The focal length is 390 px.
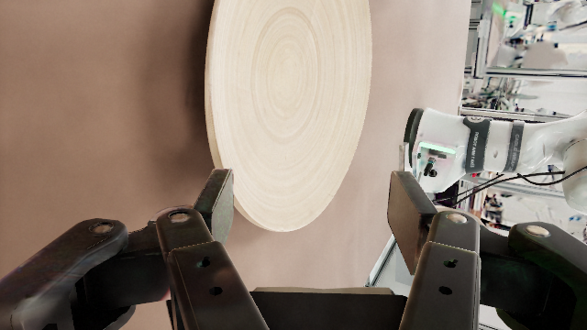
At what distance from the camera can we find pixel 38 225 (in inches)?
8.77

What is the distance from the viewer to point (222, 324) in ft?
0.205

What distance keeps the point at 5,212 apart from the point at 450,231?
0.723ft

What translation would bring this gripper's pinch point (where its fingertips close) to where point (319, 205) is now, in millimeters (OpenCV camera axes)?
(21, 35, 286)

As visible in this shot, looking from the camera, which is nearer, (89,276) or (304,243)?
(89,276)

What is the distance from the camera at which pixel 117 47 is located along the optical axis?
9.74 inches

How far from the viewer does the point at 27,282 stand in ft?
0.255

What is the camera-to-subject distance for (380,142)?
736 mm

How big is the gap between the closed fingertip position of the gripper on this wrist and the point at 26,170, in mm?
163

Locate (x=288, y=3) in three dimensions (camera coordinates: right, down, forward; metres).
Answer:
(-0.005, -0.152, 0.369)

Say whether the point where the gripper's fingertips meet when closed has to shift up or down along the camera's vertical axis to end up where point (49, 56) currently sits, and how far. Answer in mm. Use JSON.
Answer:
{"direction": "up", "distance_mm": 70}

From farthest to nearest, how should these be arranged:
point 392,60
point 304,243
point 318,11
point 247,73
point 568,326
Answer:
point 392,60 > point 304,243 > point 318,11 > point 247,73 > point 568,326

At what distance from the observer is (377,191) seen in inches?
30.35

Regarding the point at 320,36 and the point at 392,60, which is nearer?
the point at 320,36

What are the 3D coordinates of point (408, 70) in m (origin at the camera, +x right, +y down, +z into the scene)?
(0.241, -0.199, 0.822)

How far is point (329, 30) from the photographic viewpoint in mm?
441

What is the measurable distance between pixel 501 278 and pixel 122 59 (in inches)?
9.53

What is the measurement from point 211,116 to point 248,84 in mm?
84

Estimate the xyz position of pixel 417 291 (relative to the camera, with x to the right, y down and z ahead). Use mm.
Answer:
(22, 23, 71)

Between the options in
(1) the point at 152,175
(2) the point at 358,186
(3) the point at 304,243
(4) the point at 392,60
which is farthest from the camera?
(4) the point at 392,60

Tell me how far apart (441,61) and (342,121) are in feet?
2.414

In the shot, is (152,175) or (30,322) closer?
(30,322)

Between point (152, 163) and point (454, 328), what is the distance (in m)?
0.259

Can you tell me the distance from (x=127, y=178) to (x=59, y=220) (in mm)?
50

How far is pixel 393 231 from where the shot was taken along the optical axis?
14.5 centimetres

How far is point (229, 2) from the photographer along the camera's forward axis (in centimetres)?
27.5

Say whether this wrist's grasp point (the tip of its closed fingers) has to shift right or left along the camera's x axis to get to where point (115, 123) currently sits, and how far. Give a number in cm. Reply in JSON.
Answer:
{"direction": "left", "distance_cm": 12.4}
